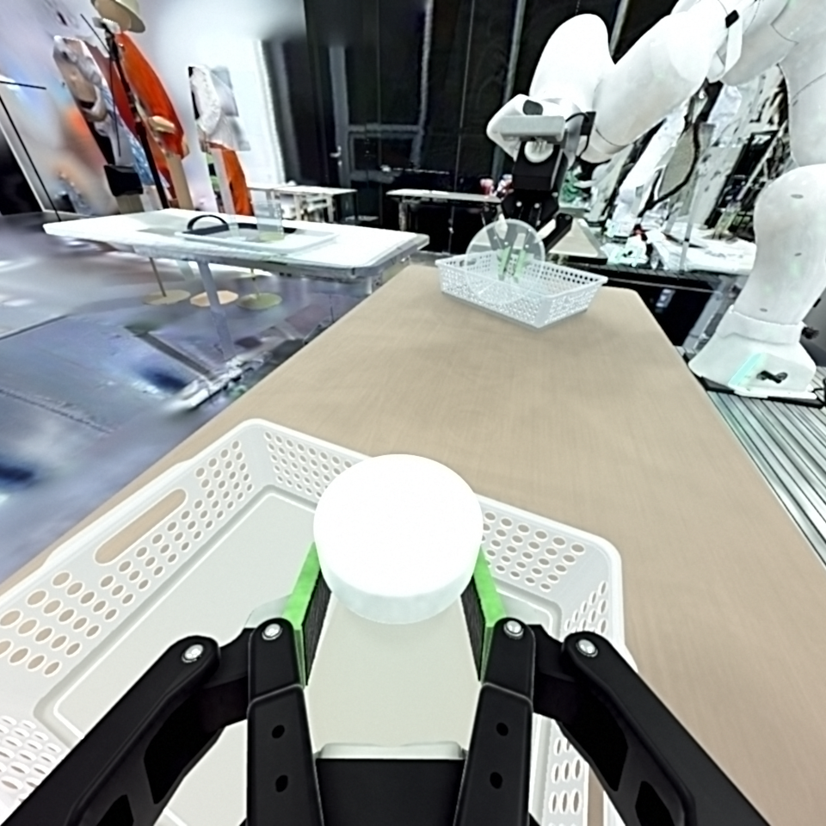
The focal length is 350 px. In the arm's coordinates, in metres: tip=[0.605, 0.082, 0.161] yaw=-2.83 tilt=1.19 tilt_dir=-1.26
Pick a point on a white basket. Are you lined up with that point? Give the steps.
White basket: pixel (246, 546)
Going straight down, the gripper lands at: (395, 667)
Error right in the picture ≈ -0.122 m
Error up in the picture ≈ 0.087 m
Picture right, in the arm's axes = (cos(yaw), sin(yaw)) = (cos(-2.83), sin(-2.83)) = (-0.952, -0.307)
Picture up, in the arm's axes = (-sin(yaw), cos(yaw)) = (0.307, -0.952)
Move = error right · picture right + error up · picture up = -0.122 · (-0.952, -0.307) + 0.087 · (0.307, -0.952) = (0.143, -0.045) m
Target = tip + move = (0.605, 0.082) + (0.143, -0.045) = (0.748, 0.037) m
Length of the move = √(0.143² + (-0.045)²) = 0.150 m
Lined up (within 0.02 m)? 0.150 ≥ 0.02, so no
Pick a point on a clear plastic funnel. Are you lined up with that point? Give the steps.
Clear plastic funnel: pixel (491, 285)
Going straight down, the gripper lands at: (395, 667)
Error right in the picture ≈ 0.126 m
Error up in the picture ≈ 0.414 m
Picture right, in the arm's axes = (cos(yaw), sin(yaw)) = (cos(-2.83), sin(-2.83)) = (-0.952, -0.307)
Picture up, in the arm's axes = (-sin(yaw), cos(yaw)) = (0.307, -0.952)
Move = error right · picture right + error up · picture up = 0.126 · (-0.952, -0.307) + 0.414 · (0.307, -0.952) = (0.007, -0.433) m
Target = tip + move = (0.605, 0.082) + (0.007, -0.433) = (0.612, -0.351) m
Length of the move = √(0.007² + (-0.433)²) = 0.433 m
Lined up (within 0.02 m)? 0.433 ≥ 0.02, so no
